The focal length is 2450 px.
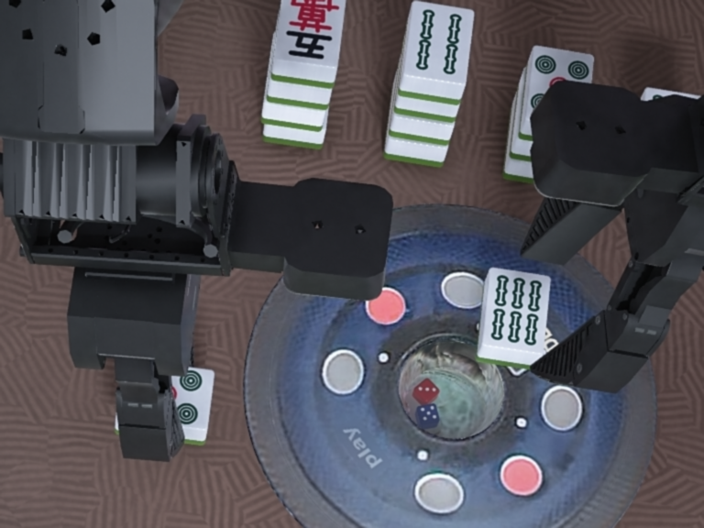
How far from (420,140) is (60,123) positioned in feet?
1.43

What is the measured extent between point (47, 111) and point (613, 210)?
0.38 m

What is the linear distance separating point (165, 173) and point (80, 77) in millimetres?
81

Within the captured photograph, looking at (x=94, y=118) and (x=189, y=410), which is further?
(x=189, y=410)

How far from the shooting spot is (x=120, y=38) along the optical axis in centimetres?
100.3

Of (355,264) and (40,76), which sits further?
(355,264)

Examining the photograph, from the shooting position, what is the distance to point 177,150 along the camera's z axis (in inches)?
42.09

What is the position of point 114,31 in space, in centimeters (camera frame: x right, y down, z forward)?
(-9.7, -9.5, 100.2)

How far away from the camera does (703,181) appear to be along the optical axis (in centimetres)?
113.1

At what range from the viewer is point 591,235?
1313mm

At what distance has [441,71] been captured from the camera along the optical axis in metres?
1.36

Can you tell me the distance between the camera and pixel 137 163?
1.07 m

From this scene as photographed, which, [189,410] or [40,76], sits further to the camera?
[189,410]

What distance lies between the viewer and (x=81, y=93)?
1.01 metres

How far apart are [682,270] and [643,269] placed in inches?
1.12

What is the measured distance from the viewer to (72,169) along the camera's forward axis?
1.08 metres

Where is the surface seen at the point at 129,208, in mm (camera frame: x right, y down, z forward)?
(-98, -24, 1080)
